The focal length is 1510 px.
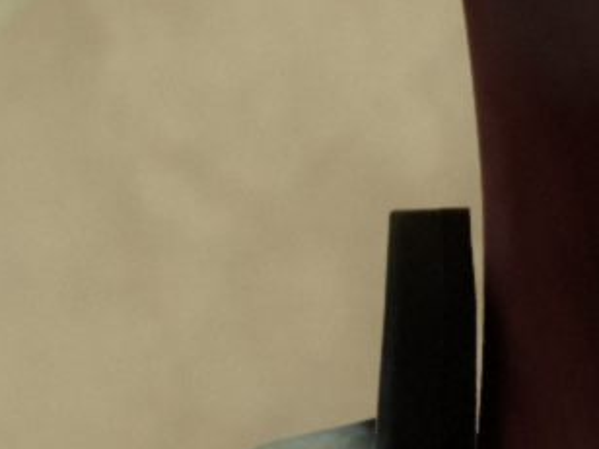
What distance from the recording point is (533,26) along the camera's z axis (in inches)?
4.50

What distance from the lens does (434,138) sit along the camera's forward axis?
0.196 metres

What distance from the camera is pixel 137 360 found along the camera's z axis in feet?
0.647

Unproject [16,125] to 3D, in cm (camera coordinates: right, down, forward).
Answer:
(-3.6, -1.3, 19.6)

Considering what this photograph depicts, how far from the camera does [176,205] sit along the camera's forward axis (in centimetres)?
19.6

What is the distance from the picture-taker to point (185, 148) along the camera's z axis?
19.6cm

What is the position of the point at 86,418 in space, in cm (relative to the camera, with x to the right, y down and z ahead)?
(-2.7, 2.5, 19.8)

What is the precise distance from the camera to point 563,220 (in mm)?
116

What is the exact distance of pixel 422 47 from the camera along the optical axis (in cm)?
19.5

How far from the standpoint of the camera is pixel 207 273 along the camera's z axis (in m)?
0.197

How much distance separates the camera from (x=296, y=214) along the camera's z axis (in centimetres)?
19.6
